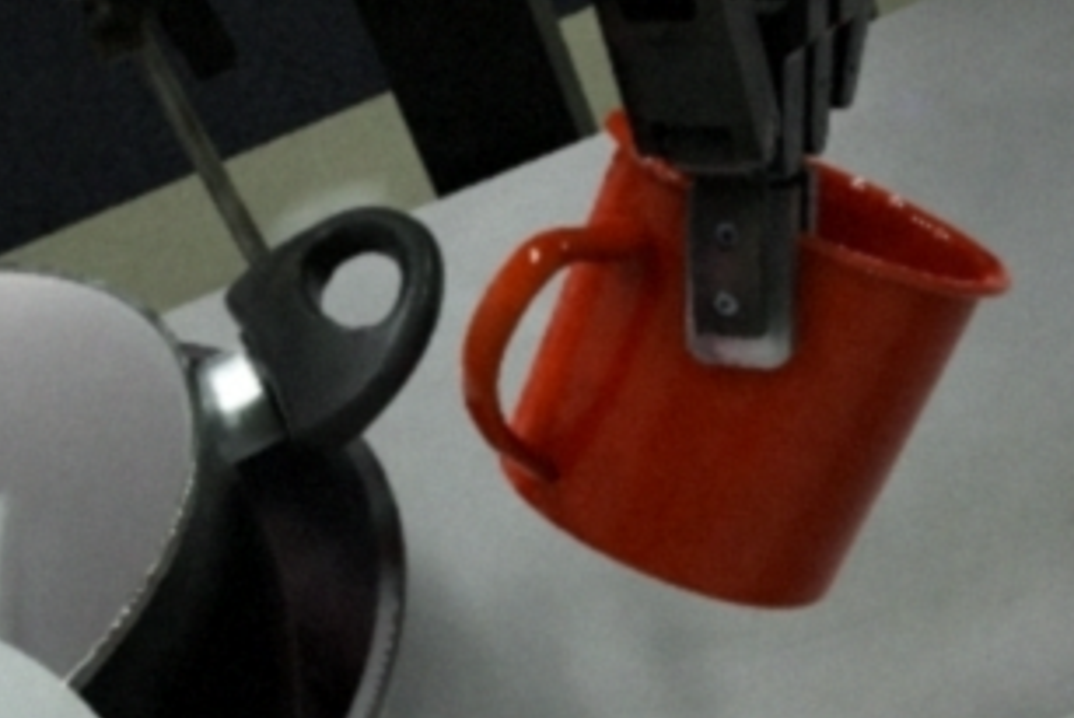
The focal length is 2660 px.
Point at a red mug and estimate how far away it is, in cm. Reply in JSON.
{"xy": [690, 471], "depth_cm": 54.7}
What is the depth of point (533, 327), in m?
0.836
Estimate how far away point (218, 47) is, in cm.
108.6
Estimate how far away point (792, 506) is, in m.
0.550
